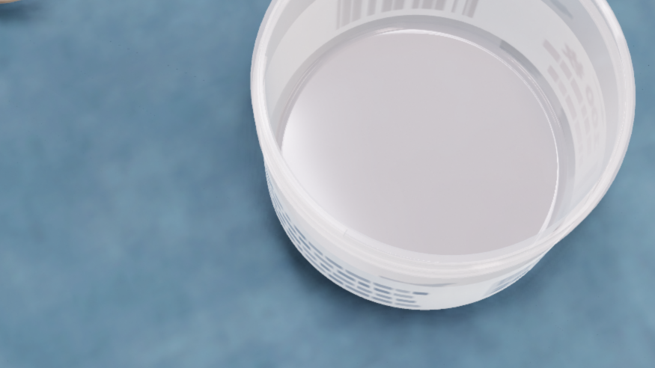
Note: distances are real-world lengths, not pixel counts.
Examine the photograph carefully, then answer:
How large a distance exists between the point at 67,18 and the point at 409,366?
0.298 feet

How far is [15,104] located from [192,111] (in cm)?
3.3

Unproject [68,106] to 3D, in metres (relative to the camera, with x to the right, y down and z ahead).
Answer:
(-0.048, -0.014, 0.190)

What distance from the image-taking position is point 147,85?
19.2cm

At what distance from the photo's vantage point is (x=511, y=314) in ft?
0.59

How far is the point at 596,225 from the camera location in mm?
185

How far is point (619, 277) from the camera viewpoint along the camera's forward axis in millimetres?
182

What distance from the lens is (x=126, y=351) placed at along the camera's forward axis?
6.99 inches

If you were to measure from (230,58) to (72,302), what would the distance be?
0.174ft

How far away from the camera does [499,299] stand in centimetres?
18.1

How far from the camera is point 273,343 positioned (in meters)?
0.18

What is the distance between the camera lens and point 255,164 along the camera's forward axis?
0.19 metres

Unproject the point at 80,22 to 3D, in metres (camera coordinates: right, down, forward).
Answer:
(-0.047, -0.030, 0.195)

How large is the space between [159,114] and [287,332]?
0.153 ft
